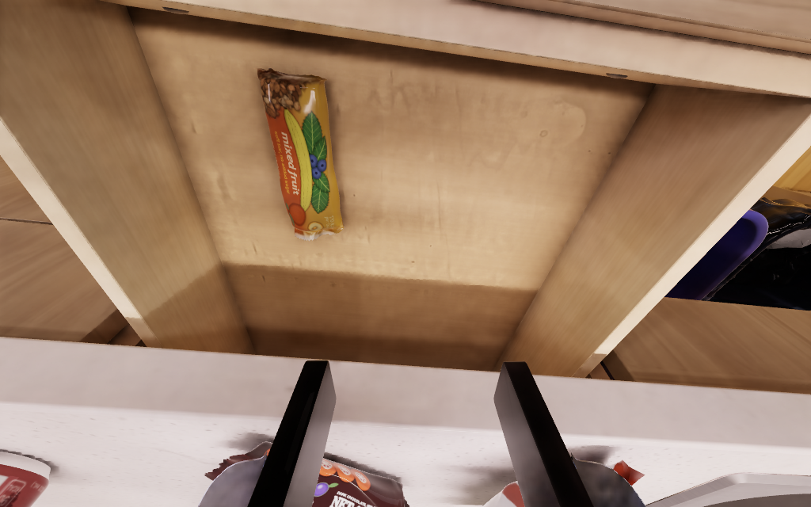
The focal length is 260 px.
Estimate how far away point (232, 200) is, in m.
0.232
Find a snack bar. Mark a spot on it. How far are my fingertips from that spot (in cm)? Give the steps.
Where the fingertips would meet: at (415, 368), depth ≈ 9.2 cm
Snack bar: at (300, 150), depth ≈ 18.1 cm
Forward = object depth - fingertip depth = 18.1 - 9.2 = 8.9 cm
Right of the fingertips ≈ -7.5 cm
Down from the fingertips ≈ -11.0 cm
Straight-line distance = √(forward² + right² + down²) = √(8.9² + (-7.5)² + (-11.0)²) = 16.0 cm
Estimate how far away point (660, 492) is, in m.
0.215
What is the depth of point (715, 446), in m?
0.158
